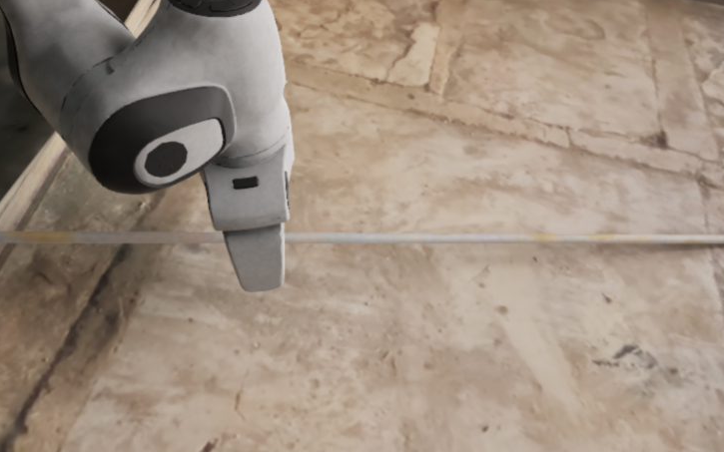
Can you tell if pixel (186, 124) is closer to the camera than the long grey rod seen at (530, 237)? yes
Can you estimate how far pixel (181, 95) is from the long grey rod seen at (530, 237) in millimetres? 460 mm
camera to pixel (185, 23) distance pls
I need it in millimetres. 499 mm
